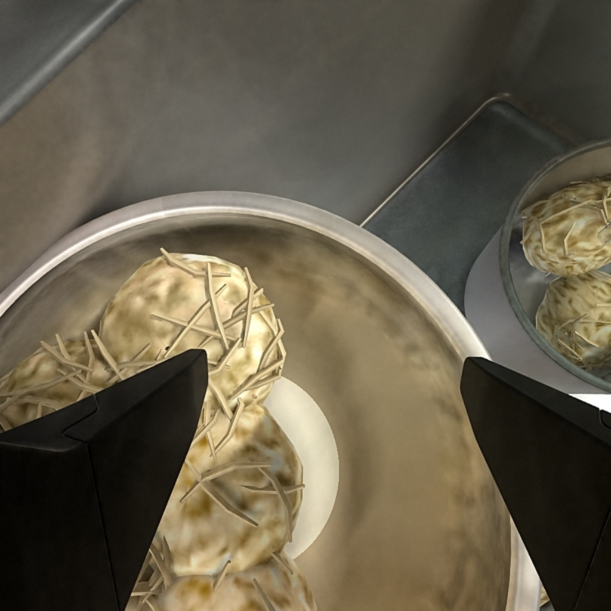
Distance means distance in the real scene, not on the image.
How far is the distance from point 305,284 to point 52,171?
116 mm

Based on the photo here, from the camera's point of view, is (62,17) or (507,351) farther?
(507,351)

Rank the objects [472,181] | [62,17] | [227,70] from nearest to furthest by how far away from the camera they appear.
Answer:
[62,17] → [227,70] → [472,181]

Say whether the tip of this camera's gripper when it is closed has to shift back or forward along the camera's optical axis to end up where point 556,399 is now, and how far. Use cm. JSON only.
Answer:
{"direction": "back", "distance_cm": 3.2}

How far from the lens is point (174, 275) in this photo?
168 mm

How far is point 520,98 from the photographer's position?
1.378ft

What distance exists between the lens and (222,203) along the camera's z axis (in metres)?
0.172

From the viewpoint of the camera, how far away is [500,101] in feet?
1.401

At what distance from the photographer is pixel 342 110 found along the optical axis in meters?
0.262

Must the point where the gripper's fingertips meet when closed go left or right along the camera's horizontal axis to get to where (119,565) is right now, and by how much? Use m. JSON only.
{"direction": "left", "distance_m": 0.039}

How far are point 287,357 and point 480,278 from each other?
0.185 metres

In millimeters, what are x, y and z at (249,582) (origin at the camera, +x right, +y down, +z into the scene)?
(-20, 100, 153)

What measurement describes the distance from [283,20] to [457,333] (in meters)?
0.151

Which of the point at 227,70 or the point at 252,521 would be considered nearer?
the point at 252,521

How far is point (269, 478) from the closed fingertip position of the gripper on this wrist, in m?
0.067

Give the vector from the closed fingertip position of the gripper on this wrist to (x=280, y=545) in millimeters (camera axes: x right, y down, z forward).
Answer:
(-17, 74, 48)

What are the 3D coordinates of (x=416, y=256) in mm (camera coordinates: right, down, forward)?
(108, -47, 408)

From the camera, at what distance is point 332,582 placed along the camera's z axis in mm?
200

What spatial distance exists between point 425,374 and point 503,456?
0.101 m

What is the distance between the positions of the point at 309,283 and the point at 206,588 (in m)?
0.133

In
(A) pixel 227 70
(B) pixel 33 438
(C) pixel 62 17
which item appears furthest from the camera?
(A) pixel 227 70

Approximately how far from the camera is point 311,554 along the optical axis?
0.208 metres

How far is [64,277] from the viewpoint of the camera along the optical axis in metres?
0.193

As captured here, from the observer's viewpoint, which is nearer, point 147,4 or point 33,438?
point 33,438

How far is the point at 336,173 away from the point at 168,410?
0.868ft

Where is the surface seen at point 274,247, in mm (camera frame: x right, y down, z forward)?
(-15, -28, 205)

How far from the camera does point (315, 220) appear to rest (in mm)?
165
